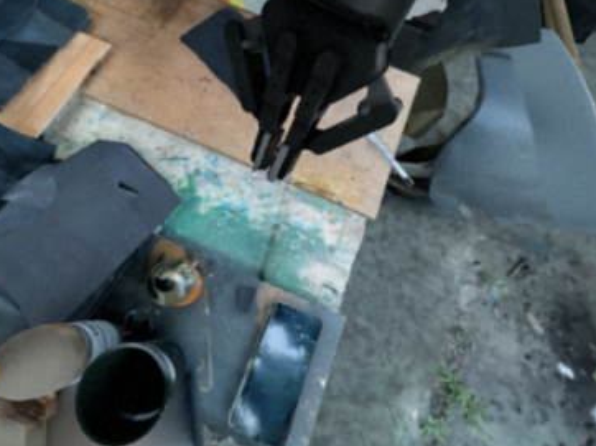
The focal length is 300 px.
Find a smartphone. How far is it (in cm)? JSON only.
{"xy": [287, 366], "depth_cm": 39.2}
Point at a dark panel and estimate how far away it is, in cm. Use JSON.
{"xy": [71, 237], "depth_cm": 41.9}
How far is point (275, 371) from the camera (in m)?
0.389
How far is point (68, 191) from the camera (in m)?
0.437
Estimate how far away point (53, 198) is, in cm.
43.0
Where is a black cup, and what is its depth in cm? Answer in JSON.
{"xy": [132, 390], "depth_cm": 37.1}
